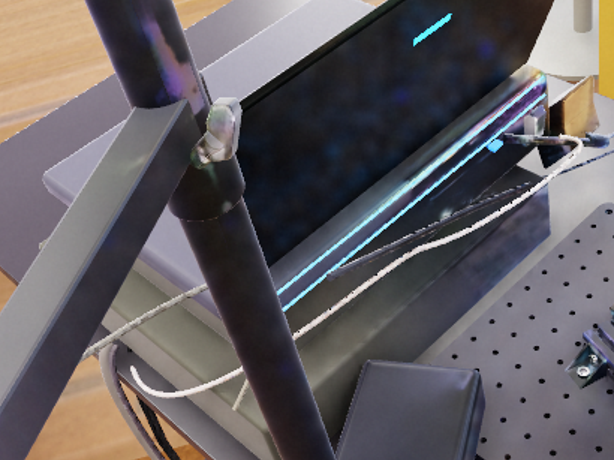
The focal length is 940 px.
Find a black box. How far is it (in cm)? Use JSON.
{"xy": [394, 412], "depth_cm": 74.0}
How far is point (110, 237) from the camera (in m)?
0.370
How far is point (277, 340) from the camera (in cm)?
54.6
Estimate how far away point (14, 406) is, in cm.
31.9
